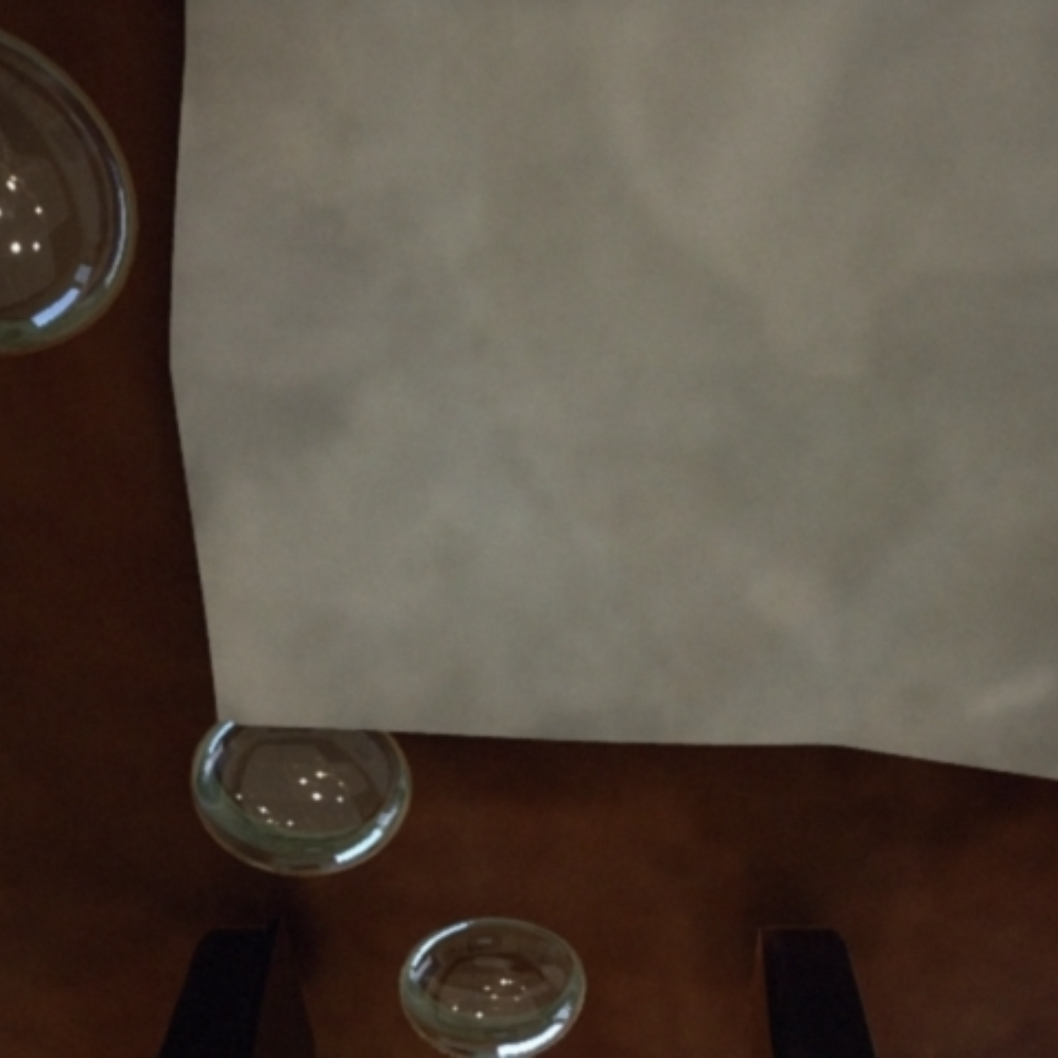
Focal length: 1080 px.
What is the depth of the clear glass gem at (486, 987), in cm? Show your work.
Actual size: about 1.8 cm
Edges: (399, 987), (585, 987)
Size in the image = 585 - 399 = 186 px
Depth = focal length * actual size / size in the image = 1080 * 1.8 / 186 = 10.5 cm
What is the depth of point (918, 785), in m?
0.096
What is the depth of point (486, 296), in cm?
6.8
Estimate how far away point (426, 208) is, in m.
0.065
